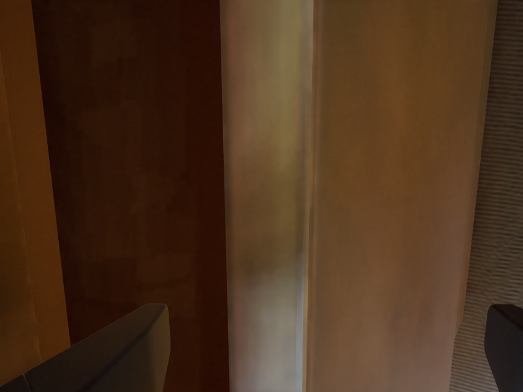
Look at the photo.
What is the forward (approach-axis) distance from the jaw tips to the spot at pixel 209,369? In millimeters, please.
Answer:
212 millimeters
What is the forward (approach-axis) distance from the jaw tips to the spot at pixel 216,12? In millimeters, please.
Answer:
207 millimeters
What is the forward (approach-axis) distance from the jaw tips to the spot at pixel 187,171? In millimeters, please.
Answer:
217 millimeters
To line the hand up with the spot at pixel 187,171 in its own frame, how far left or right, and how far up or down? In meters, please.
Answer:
0.063 meters left, 0.023 meters down
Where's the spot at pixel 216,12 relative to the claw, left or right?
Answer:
left
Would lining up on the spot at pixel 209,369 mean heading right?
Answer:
no
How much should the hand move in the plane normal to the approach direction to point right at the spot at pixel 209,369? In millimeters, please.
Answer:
53 millimeters left, 153 millimeters down
